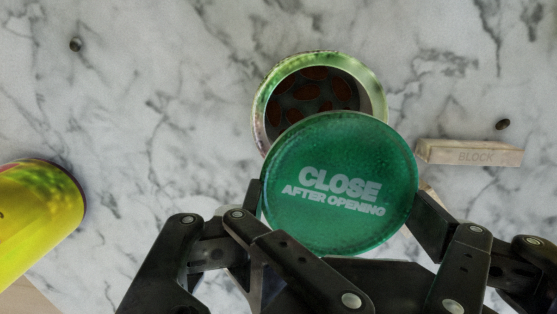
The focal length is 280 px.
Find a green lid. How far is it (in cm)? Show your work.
Pixel: (338, 161)
Edges: (272, 143), (405, 220)
Size in pixels = √((405 - 272)² + (220 - 143)²) = 154 px
Physical size ≈ 8.5 cm
Depth = focal length × physical size / size in pixels = 280 × 8.5 / 154 = 15.5 cm
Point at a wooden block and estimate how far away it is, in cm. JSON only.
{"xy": [500, 156], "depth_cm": 22.6}
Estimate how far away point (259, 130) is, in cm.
18.5
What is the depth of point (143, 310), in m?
0.07
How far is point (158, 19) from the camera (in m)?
0.22
